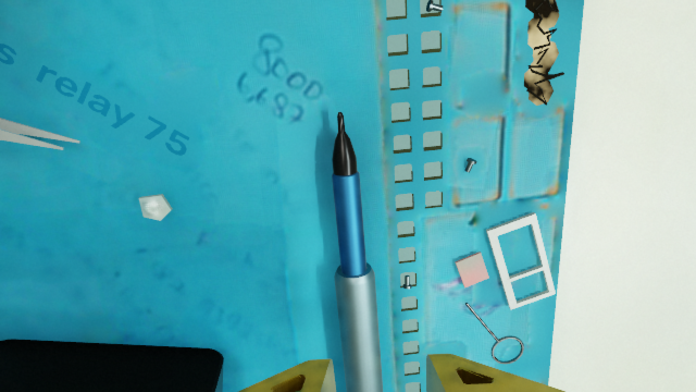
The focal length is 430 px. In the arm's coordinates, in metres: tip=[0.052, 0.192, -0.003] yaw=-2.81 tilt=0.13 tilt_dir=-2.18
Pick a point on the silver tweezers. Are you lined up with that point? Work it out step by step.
Silver tweezers: at (9, 127)
Going straight down, the gripper lands at: (363, 294)
Gap right in the image ≈ -0.085 m
Gap up in the image ≈ 0.053 m
Image right, in the arm's axes = (cos(yaw), sin(yaw)) = (cos(-2.81), sin(-2.81)) = (-0.946, -0.326)
Image up, in the arm's axes = (-sin(yaw), cos(yaw)) = (0.326, -0.946)
Move = gap right × image right + gap up × image up = -0.085 × (-0.946, -0.326) + 0.053 × (0.326, -0.946) = (0.098, -0.022) m
Target = tip + move = (0.052, 0.192) + (0.098, -0.022) = (0.150, 0.170) m
Length of the move = √(0.098² + (-0.022)²) = 0.100 m
Lined up (within 0.02 m)? 0.100 ≥ 0.02, so no
